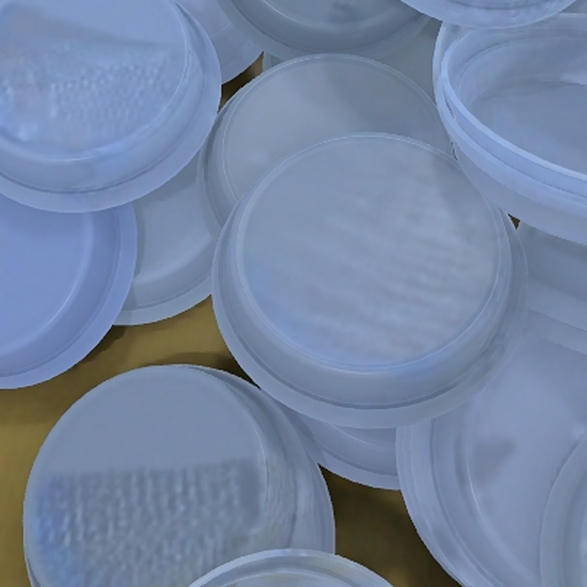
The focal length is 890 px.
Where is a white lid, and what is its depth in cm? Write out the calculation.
Position in the image: (399, 239)
Opposite edges: (263, 173), (473, 395)
Apparent size = √((473 − 263)² + (395 − 173)²) = 306 px
Physical size ≈ 7.8 cm
Depth = focal length × physical size ÷ apparent size = 890 × 7.8 ÷ 306 = 22.7 cm
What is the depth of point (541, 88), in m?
0.254
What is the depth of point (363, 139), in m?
0.244
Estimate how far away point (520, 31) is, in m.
0.256
